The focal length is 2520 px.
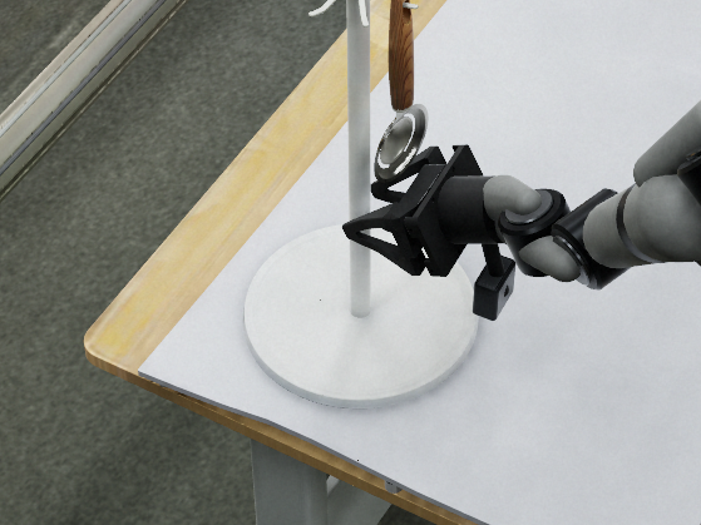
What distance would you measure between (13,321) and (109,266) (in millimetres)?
143

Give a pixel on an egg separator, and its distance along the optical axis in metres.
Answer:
(398,29), 1.962 metres

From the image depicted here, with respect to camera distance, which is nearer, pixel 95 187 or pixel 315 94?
pixel 315 94

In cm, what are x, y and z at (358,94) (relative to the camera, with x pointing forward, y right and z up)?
(205.2, 0.6, 13.7)

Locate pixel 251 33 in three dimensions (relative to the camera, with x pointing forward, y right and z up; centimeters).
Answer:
(340.6, -13.4, 31.1)

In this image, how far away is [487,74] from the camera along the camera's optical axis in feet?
8.14

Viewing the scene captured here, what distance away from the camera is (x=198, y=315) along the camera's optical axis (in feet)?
7.48

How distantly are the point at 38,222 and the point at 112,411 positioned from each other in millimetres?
326

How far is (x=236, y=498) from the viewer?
9.475 feet

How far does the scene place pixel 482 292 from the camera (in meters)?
2.14

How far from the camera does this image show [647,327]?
226.2 cm

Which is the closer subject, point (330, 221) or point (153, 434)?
point (330, 221)

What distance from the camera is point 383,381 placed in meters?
2.21

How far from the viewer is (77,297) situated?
3.10 meters

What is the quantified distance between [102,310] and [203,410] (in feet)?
2.82

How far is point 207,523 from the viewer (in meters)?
2.87

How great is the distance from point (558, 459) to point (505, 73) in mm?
477

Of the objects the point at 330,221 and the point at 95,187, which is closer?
the point at 330,221
